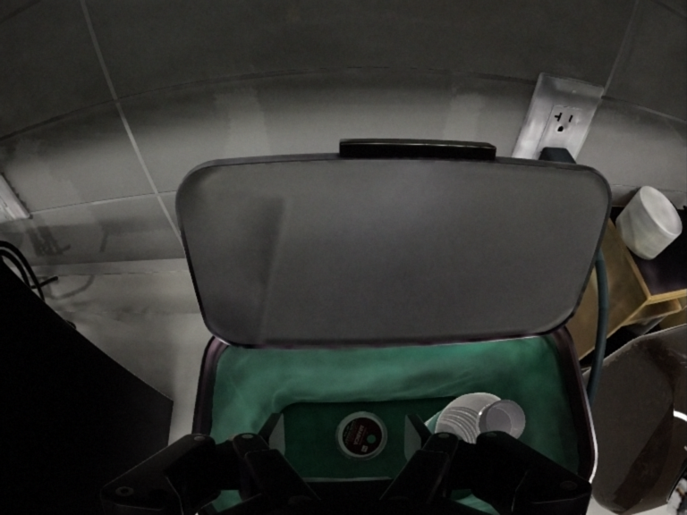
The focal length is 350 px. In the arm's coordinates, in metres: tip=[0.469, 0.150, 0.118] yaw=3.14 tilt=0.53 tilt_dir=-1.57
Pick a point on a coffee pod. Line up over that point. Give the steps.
Coffee pod: at (364, 438)
Where the gripper would land: (344, 454)
Gap right in the picture ≈ 0.019 m
Gap up in the picture ≈ 0.016 m
Picture right, in the arm's axes = (cos(yaw), sin(yaw)) = (cos(3.14), sin(3.14)) = (-1.000, 0.002)
Picture up, in the arm's axes = (-sin(yaw), cos(yaw)) = (-0.002, -1.000)
Move = gap right × picture right + gap up × picture up = 0.019 × (-1.000, 0.002) + 0.016 × (-0.002, -1.000) = (-0.019, -0.016) m
Goal = tip + move = (0.469, 0.150) + (-0.019, -0.016) = (0.450, 0.134) m
Length of the move = √((-0.019)² + (-0.016)²) = 0.025 m
Lined up before the move (within 0.02 m)? 0.025 ≥ 0.02, so no
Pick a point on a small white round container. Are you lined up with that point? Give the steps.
Small white round container: at (640, 226)
Where the gripper would land: (344, 454)
Gap right in the picture ≈ 0.275 m
Gap up in the picture ≈ 0.140 m
Picture right, in the arm's axes = (cos(yaw), sin(yaw)) = (cos(3.14), sin(3.14)) = (-1.000, 0.002)
Picture up, in the arm's axes = (-sin(yaw), cos(yaw)) = (-0.002, -1.000)
Move = gap right × picture right + gap up × picture up = 0.275 × (-1.000, 0.002) + 0.140 × (-0.002, -1.000) = (-0.275, -0.139) m
Goal = tip + move = (0.469, 0.150) + (-0.275, -0.139) = (0.194, 0.011) m
Length of the move = √((-0.275)² + (-0.139)²) = 0.308 m
Lined up (within 0.02 m)? 0.308 ≥ 0.02, so no
